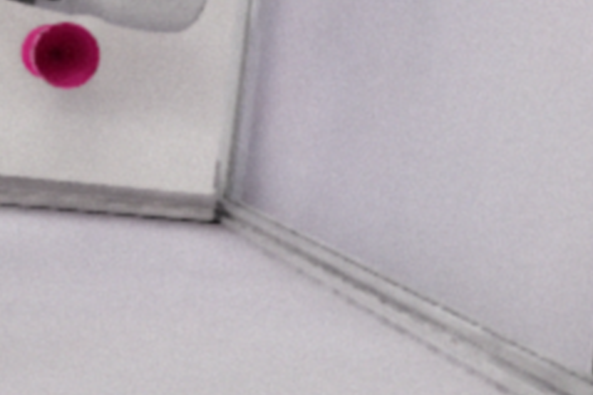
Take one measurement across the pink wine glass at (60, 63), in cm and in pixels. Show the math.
Actual size ≈ 8.4 cm
Edges: (60, 22), (60, 86)
Size in pixels = 86 - 22 = 64 px
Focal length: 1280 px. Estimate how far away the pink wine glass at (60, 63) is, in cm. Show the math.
Depth = focal length * actual size / size in pixels = 1280 * 8.4 / 64 = 168.0 cm
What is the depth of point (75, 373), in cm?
94.3
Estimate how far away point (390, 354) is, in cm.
116.1
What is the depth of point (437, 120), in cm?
132.0
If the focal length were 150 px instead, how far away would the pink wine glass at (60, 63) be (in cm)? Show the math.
Depth = focal length * actual size / size in pixels = 150 * 8.4 / 64 = 19.7 cm
